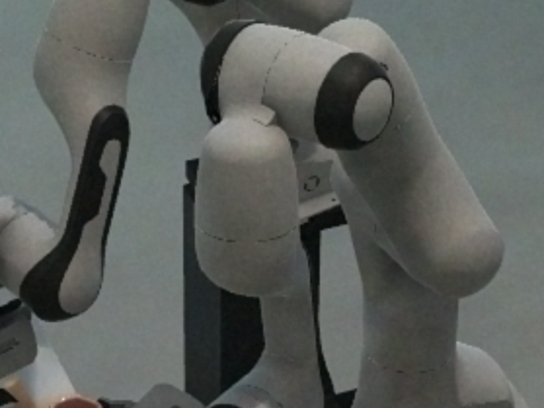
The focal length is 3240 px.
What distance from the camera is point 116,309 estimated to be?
5.273m

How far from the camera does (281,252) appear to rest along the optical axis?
3383 millimetres

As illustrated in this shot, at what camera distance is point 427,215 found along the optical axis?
11.707ft

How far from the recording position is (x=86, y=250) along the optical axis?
367.7 cm

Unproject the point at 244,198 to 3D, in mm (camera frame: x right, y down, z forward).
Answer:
(-28, -6, 3342)

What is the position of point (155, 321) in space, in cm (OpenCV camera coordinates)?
(-19.0, 19.0, 525.1)

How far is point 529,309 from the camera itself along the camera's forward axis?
5.285m

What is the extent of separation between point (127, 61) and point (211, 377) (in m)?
0.802

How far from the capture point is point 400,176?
3.543 m

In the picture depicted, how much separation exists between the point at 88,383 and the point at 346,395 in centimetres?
126.6

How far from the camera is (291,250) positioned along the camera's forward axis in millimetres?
3397

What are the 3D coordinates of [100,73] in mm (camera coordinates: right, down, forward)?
(-193, -147, 3651)

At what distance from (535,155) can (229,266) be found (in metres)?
2.292

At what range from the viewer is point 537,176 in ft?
18.253

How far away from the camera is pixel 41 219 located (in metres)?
3.726
